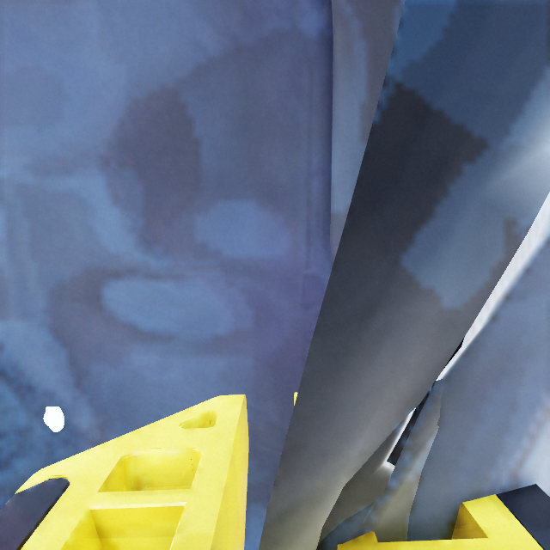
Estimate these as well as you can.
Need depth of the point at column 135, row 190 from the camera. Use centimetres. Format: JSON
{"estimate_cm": 19.8}
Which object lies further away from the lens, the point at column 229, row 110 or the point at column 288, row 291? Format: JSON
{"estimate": "point at column 288, row 291"}
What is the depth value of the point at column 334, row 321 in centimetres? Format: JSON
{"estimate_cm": 2.9}
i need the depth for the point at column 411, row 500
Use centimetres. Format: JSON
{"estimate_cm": 5.3}
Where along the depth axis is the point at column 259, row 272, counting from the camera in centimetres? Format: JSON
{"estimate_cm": 21.2}
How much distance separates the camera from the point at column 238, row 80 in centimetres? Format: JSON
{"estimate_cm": 17.9}
